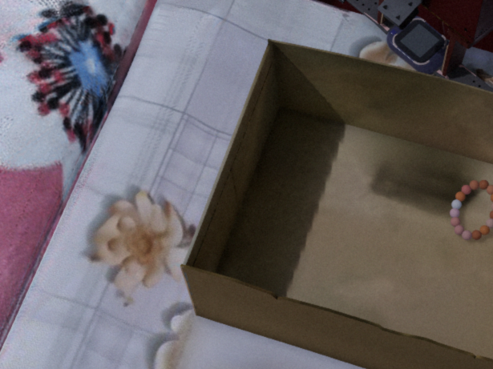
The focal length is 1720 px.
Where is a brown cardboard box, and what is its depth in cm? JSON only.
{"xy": [334, 200], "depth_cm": 156.2}
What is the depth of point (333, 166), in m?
1.577
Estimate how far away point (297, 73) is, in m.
1.541
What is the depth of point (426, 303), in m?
1.513
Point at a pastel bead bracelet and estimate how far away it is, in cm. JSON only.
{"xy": [454, 221], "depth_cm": 153.1}
